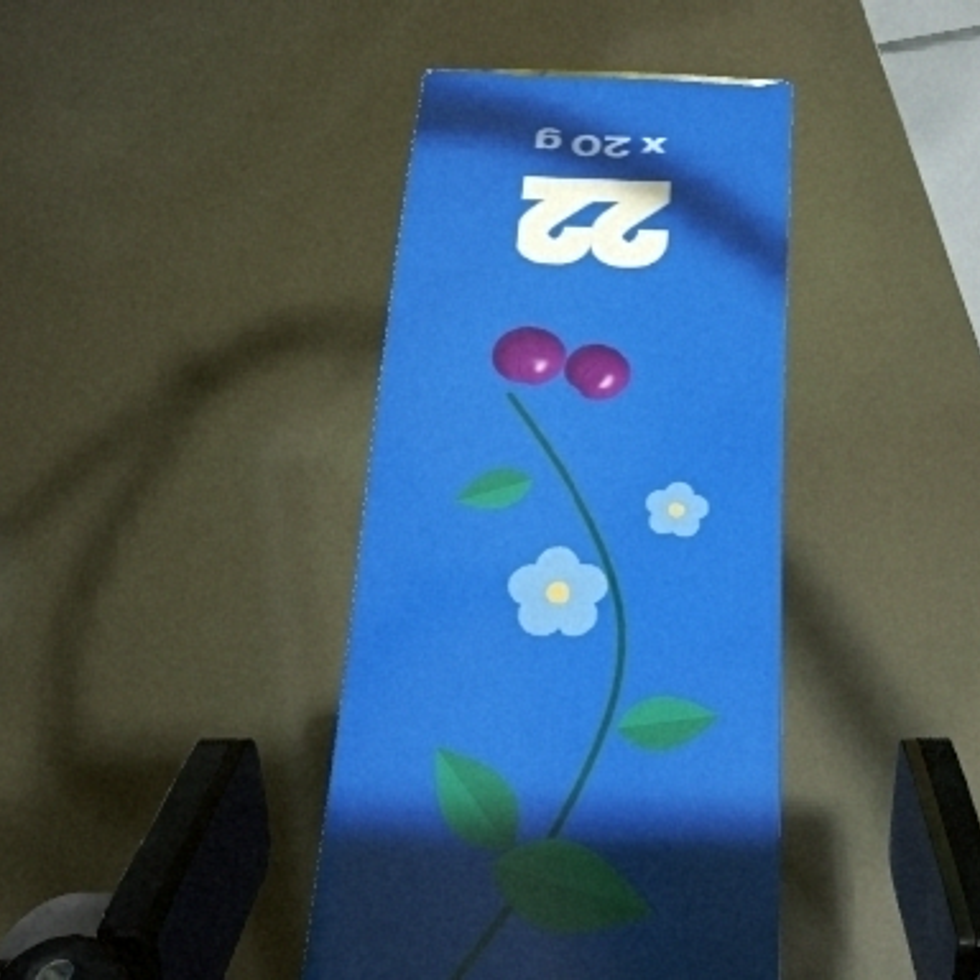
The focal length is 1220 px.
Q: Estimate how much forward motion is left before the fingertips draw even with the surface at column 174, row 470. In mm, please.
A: 170mm.
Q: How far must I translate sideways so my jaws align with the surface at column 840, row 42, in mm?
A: Right 72mm.
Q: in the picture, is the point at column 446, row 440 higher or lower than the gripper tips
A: Higher.
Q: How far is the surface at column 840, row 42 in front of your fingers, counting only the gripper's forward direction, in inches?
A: 11in.
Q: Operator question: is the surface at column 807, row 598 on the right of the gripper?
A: Yes.
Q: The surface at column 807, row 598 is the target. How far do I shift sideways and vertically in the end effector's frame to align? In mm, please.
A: Right 53mm / down 55mm.
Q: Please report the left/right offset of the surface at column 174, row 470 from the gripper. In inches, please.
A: Left 5in.
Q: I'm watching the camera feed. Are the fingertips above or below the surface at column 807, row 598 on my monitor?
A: Below.
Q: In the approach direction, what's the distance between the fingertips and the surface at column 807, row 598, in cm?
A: 14cm.
